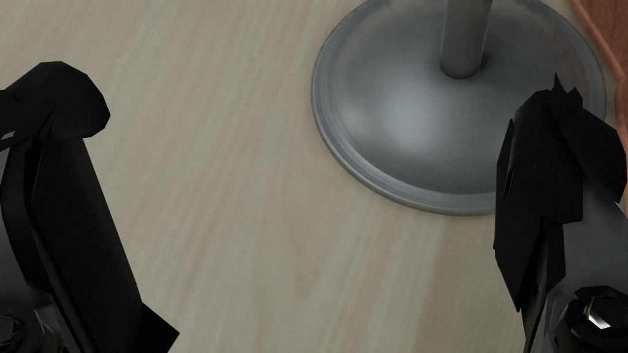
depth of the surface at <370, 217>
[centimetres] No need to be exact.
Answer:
35 cm.
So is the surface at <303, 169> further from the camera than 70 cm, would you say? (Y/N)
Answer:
N.
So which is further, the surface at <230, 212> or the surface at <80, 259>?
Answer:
The surface at <230, 212>.
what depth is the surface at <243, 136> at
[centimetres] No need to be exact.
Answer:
38 cm.
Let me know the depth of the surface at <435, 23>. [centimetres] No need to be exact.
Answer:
39 cm.
